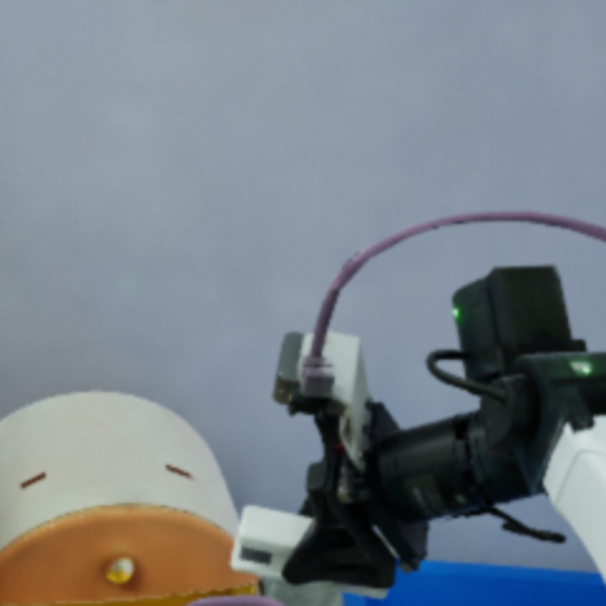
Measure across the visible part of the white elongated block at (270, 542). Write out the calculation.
Physical size ≈ 4.6 cm
Opposite edges: (263, 575), (277, 510)
Size in the image = √((277 - 263)² + (575 - 510)²) = 66 px
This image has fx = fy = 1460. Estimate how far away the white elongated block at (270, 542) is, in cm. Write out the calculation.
Distance = focal length · physical size / size in the image = 1460 · 4.6 / 66 = 101.8 cm
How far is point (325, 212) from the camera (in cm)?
118.9
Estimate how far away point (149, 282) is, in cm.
122.2
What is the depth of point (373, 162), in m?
1.17
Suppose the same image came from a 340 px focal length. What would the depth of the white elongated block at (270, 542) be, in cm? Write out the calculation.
Distance = focal length · physical size / size in the image = 340 · 4.6 / 66 = 23.7 cm
